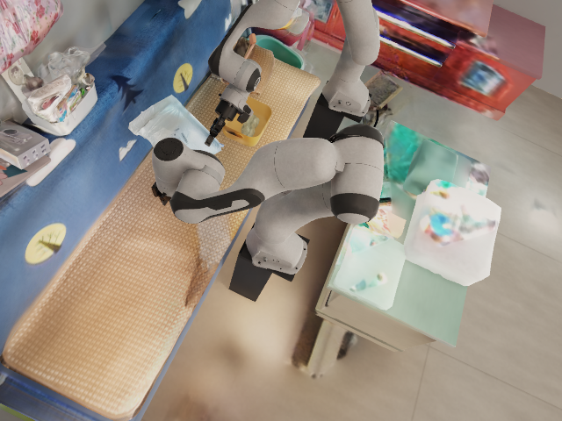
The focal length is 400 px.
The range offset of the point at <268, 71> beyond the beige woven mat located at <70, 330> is 55 centimetres.
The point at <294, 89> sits 199 centimetres from the camera.
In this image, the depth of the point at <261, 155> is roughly 86 centimetres.
